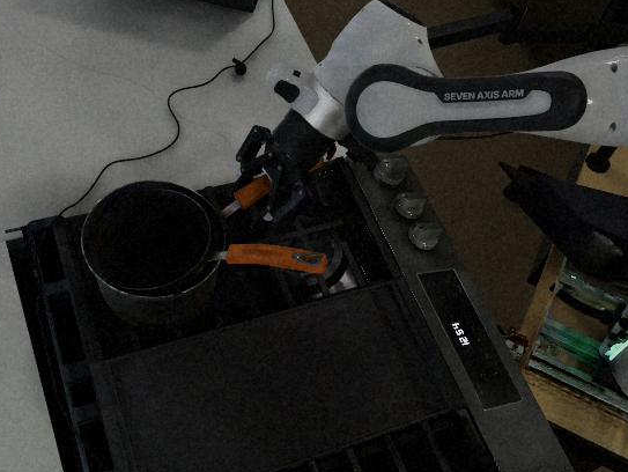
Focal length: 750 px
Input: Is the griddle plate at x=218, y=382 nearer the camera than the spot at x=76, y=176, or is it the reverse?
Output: griddle plate at x=218, y=382
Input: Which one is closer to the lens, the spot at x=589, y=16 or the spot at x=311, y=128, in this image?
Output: spot at x=311, y=128
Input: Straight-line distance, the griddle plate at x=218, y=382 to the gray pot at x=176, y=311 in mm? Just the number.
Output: 119
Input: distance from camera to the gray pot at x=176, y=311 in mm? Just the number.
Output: 1044
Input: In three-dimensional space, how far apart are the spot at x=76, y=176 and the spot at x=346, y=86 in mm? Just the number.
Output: 547
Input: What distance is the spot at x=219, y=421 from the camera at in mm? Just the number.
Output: 1035
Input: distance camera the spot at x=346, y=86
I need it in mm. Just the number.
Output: 943
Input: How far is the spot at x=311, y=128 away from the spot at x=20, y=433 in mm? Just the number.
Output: 572
